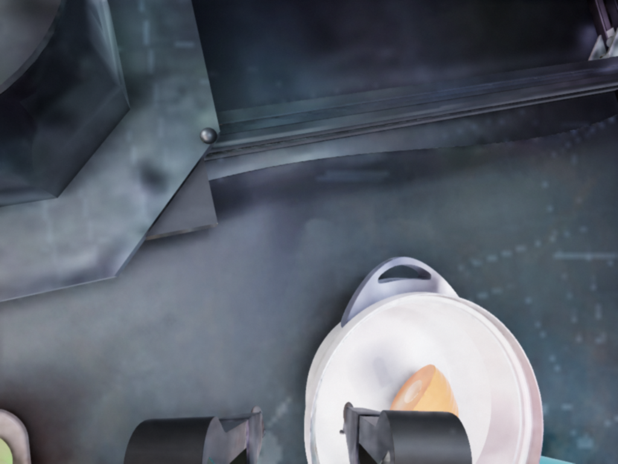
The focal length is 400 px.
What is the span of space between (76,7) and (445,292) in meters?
0.19

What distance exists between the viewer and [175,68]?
0.20 metres

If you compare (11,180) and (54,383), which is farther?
(54,383)

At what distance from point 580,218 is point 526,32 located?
147mm

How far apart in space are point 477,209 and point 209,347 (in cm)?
19.4

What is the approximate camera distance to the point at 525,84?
0.914ft

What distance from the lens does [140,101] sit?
190mm

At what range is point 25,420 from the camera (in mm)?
190

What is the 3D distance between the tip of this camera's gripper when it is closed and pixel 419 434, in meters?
0.09

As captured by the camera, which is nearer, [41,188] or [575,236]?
[41,188]

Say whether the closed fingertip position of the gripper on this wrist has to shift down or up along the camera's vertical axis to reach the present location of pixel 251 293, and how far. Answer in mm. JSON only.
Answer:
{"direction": "up", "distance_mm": 48}

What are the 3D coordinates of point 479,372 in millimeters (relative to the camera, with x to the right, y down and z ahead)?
(97, 80, 226)

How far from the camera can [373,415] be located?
144 mm

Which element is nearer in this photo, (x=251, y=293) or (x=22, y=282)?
(x=22, y=282)

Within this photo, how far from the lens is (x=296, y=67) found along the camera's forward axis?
25.0 cm

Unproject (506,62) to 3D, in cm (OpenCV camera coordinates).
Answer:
(14.6, -12.6, 29.5)

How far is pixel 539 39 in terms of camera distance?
306 mm

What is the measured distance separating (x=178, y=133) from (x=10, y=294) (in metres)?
0.10

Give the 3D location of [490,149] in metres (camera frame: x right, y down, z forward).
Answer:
(0.127, -0.058, 0.278)

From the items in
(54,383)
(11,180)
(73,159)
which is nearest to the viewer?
(11,180)

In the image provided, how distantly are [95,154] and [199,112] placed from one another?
5.2cm

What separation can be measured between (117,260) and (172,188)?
41 mm

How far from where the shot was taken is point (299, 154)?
0.24 m

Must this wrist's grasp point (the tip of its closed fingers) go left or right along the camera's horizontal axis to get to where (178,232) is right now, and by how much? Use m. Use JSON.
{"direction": "left", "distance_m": 0.062}

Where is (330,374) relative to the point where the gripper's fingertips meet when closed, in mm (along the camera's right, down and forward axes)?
(15, -2, 54)

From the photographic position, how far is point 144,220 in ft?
0.60

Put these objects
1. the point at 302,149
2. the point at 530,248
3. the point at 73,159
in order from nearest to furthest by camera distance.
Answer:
the point at 73,159, the point at 302,149, the point at 530,248
